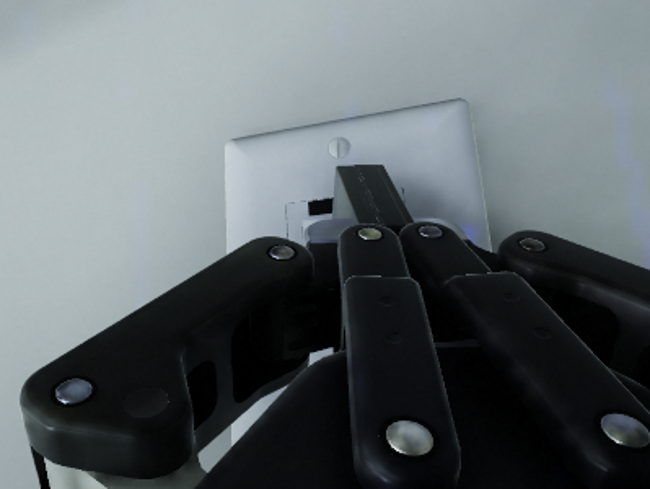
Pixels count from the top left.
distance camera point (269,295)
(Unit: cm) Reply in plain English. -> Point (269,295) lies at roughly 12 centimeters from the camera.
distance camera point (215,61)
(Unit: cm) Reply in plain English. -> Point (215,61) lies at roughly 22 centimeters from the camera.
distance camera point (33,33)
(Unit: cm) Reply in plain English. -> Point (33,33) lies at roughly 24 centimeters from the camera.
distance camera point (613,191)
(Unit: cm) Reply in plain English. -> Point (613,191) lies at roughly 18 centimeters from the camera.
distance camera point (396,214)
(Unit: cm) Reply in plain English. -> Point (396,214) lies at roughly 14 centimeters from the camera.
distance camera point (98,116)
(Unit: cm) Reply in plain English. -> Point (98,116) lies at roughly 22 centimeters from the camera.
